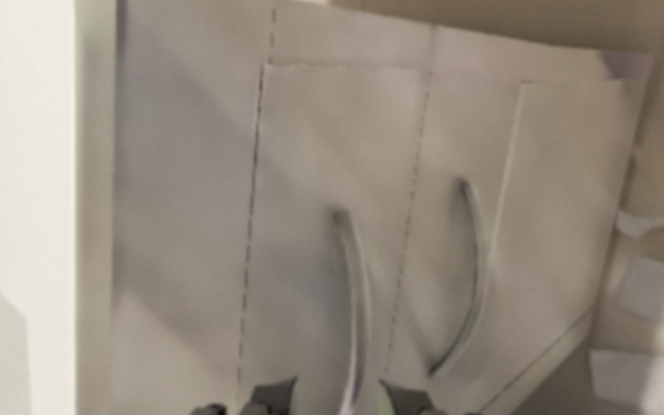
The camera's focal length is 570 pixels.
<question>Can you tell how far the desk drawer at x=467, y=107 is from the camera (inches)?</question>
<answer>15.5 inches</answer>
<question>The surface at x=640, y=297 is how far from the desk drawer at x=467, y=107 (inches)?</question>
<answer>22.0 inches</answer>
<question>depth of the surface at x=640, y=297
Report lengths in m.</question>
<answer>0.813 metres</answer>
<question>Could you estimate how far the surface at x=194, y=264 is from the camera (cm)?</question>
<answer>23.6 centimetres</answer>
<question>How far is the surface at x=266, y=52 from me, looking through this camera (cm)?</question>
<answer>23.8 centimetres</answer>
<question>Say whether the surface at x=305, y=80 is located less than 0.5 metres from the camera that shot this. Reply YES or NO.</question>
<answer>YES</answer>
